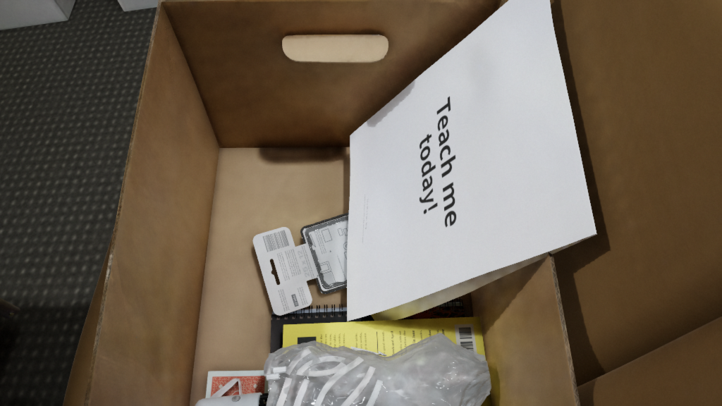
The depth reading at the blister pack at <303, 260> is 24.8 inches.
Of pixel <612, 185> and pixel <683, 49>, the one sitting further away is pixel <612, 185>.
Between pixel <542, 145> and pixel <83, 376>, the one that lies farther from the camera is pixel <83, 376>.
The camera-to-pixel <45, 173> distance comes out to 56.8 inches.
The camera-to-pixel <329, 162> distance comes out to 28.1 inches.
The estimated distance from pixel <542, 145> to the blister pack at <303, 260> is 12.5 inches.
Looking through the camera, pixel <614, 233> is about 14.6 inches away.
